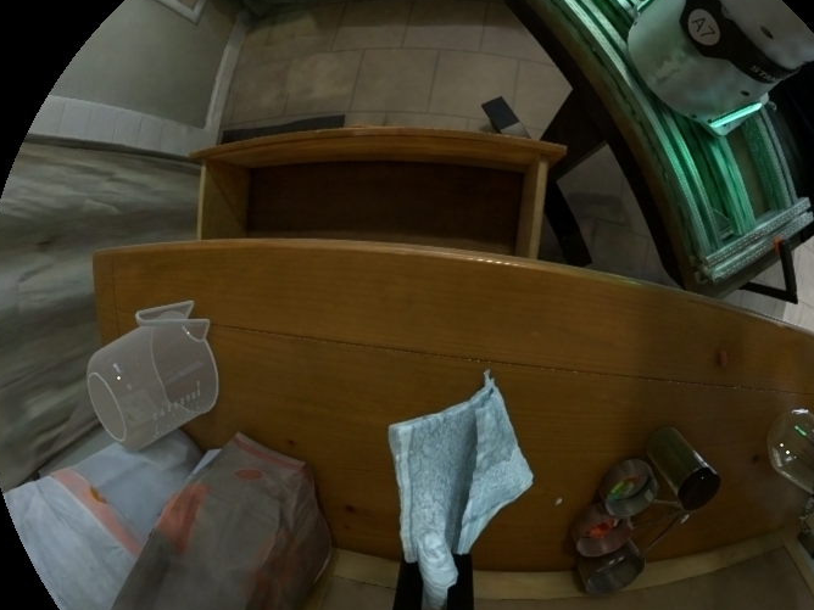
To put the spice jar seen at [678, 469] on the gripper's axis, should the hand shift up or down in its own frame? down
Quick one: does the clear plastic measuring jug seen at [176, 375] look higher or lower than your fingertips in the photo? higher
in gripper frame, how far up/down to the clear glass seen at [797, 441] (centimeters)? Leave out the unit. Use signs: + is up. -6.7
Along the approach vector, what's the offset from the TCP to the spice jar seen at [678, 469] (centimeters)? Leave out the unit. 13.9
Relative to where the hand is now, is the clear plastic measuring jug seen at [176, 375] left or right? left
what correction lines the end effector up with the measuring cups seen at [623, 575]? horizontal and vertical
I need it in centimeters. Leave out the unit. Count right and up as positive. 24.1, -28.7
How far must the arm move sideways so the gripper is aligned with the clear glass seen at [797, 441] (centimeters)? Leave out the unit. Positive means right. 41.9
